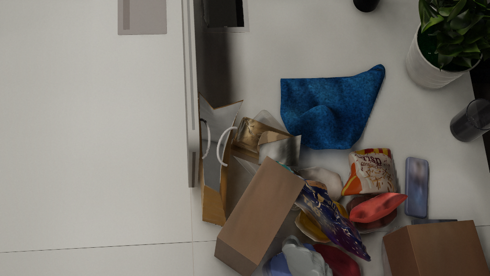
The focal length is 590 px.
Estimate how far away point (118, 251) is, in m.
1.265
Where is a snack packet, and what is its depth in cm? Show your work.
Location: (378, 167)
Opposite edges: (348, 172), (393, 169)
Size in pixels = sqrt((393 - 348)**2 + (172 - 169)**2) = 45 px
True size ~ 9.9 cm
Distance from the camera = focal length * true size / size in pixels = 590 * 9.9 / 45 = 129.8 cm
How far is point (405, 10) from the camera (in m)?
1.509
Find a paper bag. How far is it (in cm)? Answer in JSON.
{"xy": [221, 122], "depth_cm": 119.8}
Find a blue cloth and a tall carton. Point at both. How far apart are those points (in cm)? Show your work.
Blue cloth: pixel (308, 100), depth ~ 139.8 cm
Tall carton: pixel (235, 236), depth ~ 104.2 cm
Offset in the image plane ~ 31.4 cm
Depth offset = 139.8 - 104.2 = 35.6 cm
Total distance = sqrt(offset in the image plane**2 + depth offset**2) = sqrt(31.4**2 + 35.6**2) = 47.5 cm
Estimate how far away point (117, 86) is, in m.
1.383
